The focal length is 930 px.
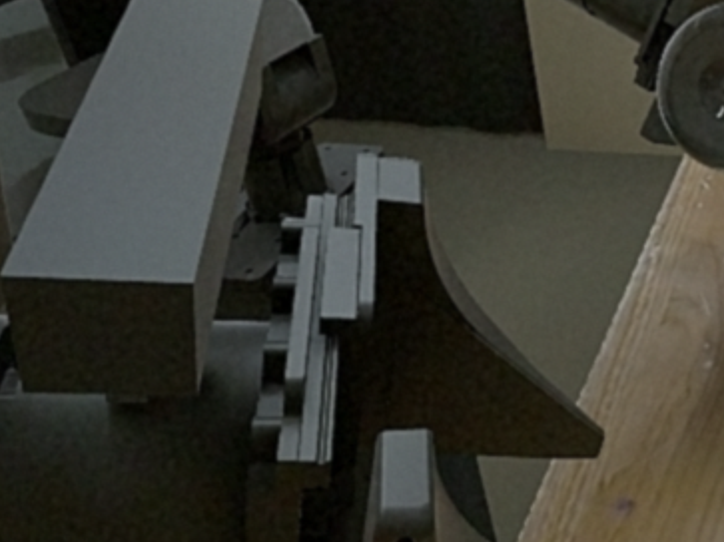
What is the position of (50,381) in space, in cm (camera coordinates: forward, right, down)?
(16.1, -4.5, 1.6)

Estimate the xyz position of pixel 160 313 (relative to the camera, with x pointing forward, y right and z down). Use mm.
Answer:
(151, -28, 6)

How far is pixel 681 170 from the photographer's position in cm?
71.2

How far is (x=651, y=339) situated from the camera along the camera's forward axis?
1.853ft

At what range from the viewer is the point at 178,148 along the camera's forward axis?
0.17m

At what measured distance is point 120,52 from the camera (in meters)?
0.19

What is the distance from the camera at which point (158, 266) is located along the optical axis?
0.15 meters

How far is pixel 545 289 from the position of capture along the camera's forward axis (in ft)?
6.74

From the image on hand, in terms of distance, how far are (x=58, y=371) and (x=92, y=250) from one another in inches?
0.84

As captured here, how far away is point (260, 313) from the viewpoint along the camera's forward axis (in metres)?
0.79

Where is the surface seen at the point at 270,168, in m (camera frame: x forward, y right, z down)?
(0.747, -0.064, -0.081)

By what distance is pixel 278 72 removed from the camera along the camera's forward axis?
2.294ft

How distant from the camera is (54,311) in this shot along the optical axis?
0.15 meters
